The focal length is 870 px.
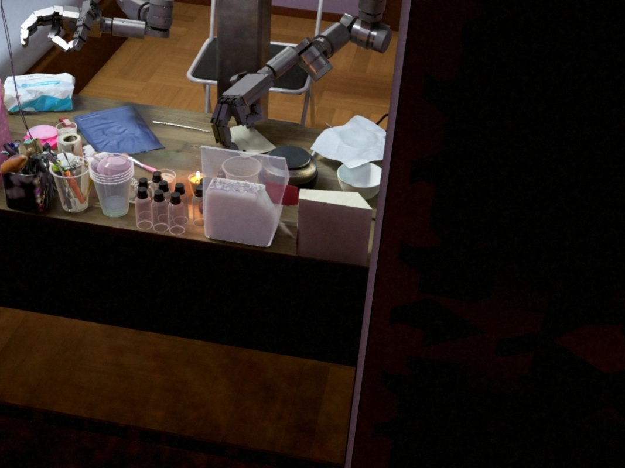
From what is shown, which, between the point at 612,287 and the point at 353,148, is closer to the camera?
the point at 612,287

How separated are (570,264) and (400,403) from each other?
39.9cm

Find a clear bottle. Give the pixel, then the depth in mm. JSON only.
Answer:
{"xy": [145, 203], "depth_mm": 1954}

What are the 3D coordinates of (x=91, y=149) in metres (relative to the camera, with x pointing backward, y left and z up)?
(-2.064, 0.527, 0.202)

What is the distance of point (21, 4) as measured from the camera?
3698 mm

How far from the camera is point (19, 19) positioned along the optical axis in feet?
11.733

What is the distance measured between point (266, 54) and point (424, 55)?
1685mm

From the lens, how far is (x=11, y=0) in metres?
3.732

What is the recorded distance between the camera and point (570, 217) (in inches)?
45.49

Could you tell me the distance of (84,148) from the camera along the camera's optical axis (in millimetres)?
2064

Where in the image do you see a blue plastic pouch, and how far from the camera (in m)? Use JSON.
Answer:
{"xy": [132, 129], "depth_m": 2.327}

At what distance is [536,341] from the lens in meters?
1.265

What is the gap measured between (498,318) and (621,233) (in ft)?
0.761

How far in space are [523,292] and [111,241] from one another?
115.4 centimetres

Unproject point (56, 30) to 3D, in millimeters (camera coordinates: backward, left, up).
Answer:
(-2440, 720, 573)

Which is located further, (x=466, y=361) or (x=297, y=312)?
(x=297, y=312)

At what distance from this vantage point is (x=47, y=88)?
237.4 cm

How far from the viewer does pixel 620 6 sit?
963 millimetres

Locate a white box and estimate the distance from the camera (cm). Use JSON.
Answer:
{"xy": [333, 237], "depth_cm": 190.1}

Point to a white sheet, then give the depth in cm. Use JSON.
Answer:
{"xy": [356, 142], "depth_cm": 224.4}

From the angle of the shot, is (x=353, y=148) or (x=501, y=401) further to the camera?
(x=353, y=148)
